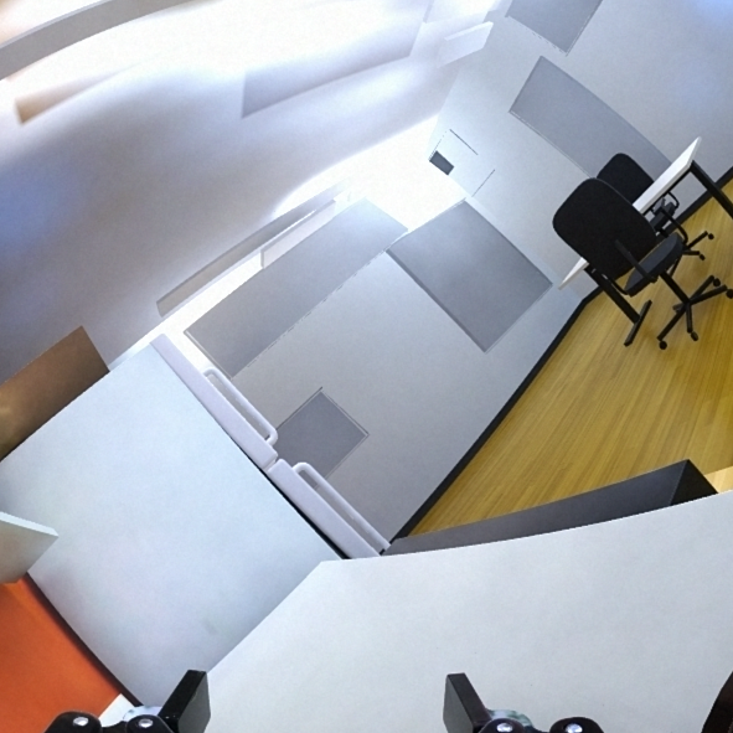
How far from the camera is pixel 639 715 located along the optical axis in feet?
0.396

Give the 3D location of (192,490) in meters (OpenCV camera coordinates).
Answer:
(-0.460, 0.328, 1.168)

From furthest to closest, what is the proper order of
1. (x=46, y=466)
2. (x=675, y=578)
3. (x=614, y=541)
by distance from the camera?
(x=46, y=466) → (x=614, y=541) → (x=675, y=578)

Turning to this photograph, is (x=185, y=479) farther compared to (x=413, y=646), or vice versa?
(x=185, y=479)

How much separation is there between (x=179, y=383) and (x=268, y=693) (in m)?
0.971

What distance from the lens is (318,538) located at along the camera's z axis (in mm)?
1209

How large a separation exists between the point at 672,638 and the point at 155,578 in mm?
1204

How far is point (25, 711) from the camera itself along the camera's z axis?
0.465 metres

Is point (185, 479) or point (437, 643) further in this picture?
point (185, 479)

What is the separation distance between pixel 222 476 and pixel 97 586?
46.0cm

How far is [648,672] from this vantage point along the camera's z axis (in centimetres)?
13.6

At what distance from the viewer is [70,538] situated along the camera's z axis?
39.95 inches

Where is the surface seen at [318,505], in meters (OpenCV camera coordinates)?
(-0.130, 0.378, 1.247)

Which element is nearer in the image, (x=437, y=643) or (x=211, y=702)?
(x=437, y=643)

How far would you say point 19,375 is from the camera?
1.156m

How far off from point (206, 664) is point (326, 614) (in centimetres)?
64.1

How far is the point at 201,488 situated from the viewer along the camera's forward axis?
3.865 ft

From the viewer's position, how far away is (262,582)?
112.0 cm

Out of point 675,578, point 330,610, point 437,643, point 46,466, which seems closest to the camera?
point 675,578

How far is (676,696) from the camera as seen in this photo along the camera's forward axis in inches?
4.50

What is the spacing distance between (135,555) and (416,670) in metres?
1.028

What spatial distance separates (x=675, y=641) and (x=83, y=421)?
53.75 inches

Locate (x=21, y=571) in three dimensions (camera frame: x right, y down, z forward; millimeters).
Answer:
(-793, 466, 814)
